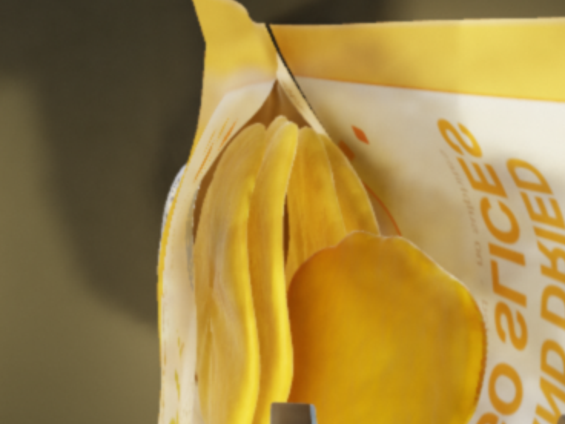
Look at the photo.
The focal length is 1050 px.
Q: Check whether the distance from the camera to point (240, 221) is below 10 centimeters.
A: No
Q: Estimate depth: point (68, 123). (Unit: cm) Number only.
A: 30.3
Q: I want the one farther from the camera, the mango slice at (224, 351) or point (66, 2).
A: point (66, 2)
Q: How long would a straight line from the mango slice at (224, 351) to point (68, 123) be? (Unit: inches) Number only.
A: 4.1
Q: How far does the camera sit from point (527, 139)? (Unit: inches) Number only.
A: 6.7
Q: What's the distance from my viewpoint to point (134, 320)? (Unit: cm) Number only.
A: 31.6
